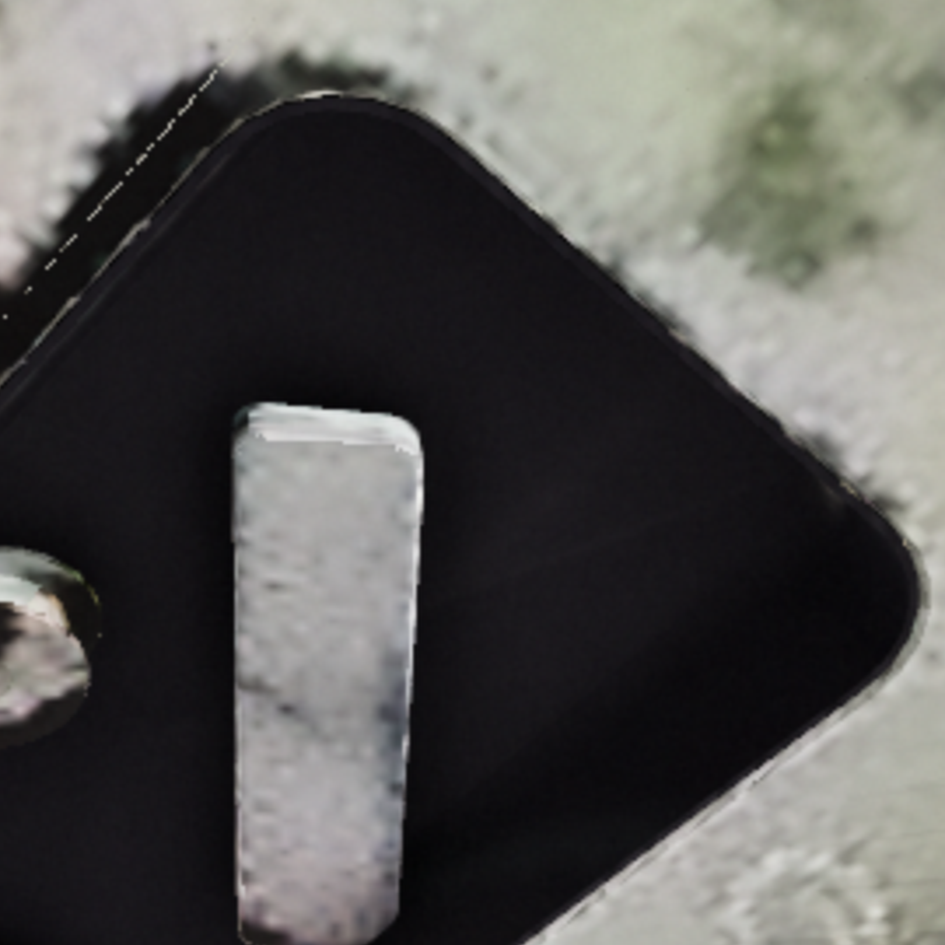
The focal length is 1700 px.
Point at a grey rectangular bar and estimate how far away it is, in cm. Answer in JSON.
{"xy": [341, 621], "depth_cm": 14.5}
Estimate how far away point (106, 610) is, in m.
0.153
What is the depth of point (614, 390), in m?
0.141
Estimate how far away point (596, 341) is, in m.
0.139
